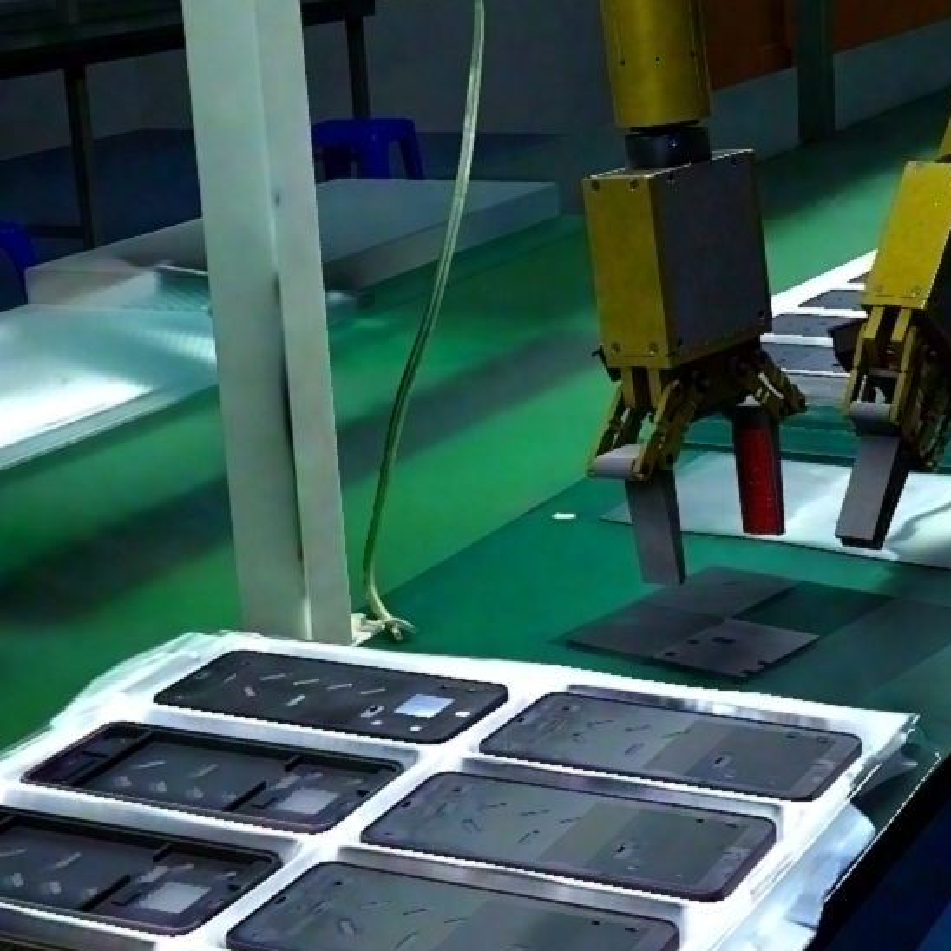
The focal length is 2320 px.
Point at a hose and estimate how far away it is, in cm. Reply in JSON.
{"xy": [453, 221], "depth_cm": 128.7}
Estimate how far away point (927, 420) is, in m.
1.285
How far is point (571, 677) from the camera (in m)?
1.127
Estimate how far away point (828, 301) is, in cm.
182.5
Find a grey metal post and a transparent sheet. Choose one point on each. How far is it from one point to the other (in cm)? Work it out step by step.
Grey metal post: at (252, 287), depth ≈ 116.8 cm
Transparent sheet: at (851, 648), depth ≈ 120.9 cm
Difference in the image plane ≈ 35.6 cm
Depth difference = 120.9 − 116.8 = 4.1 cm
Distance = √(difference in the image plane² + depth difference²) = √(35.6² + 4.1²) = 35.8 cm
